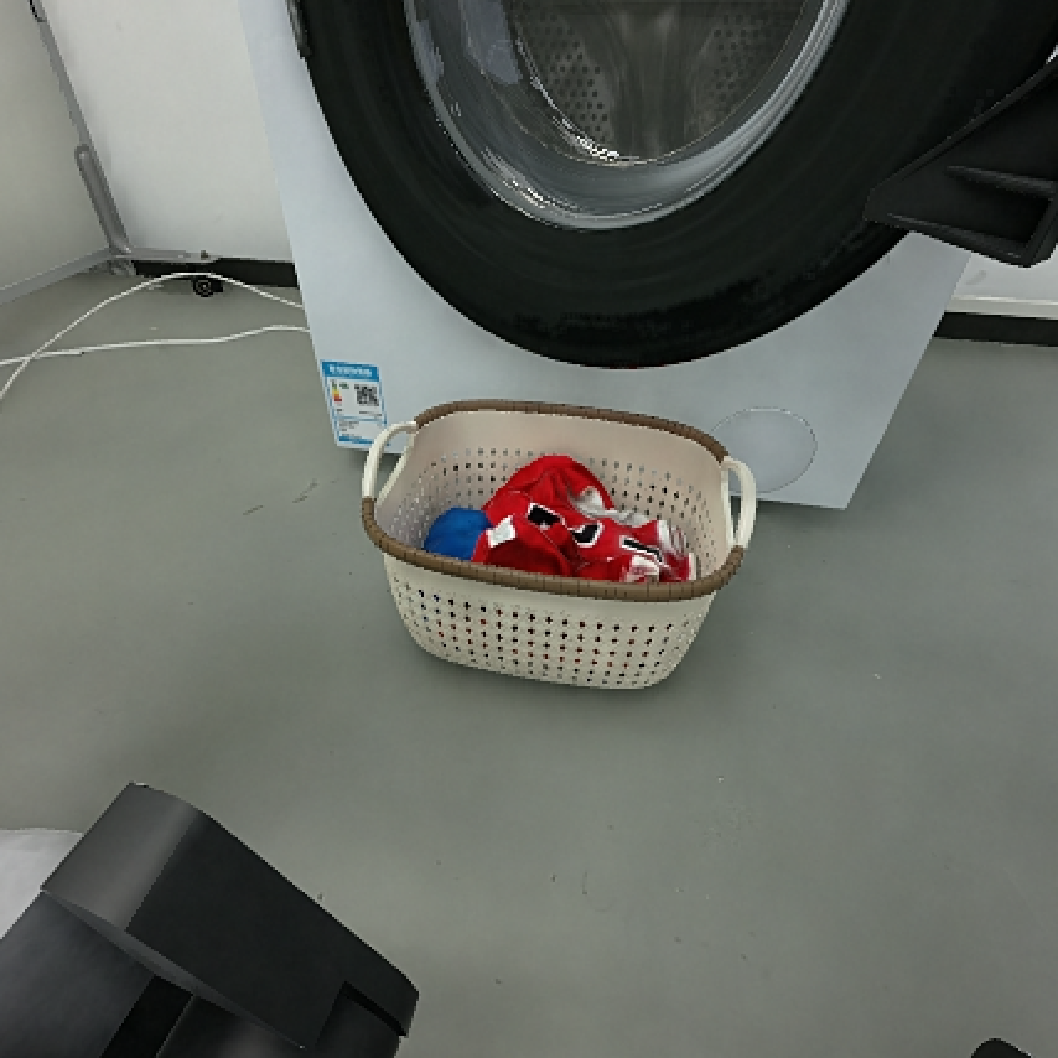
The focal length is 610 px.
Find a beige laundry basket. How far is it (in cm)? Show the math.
Location: (551, 600)
Opposite edges: (362, 514), (738, 568)
Size in the image = sqrt((738 - 362)^2 + (568 - 514)^2) = 380 px
Actual size: about 27.1 cm
Depth = focal length * actual size / size in the image = 610 * 27.1 / 380 = 43.5 cm
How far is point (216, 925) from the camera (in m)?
0.142
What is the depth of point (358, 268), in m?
0.595
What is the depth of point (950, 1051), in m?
0.340
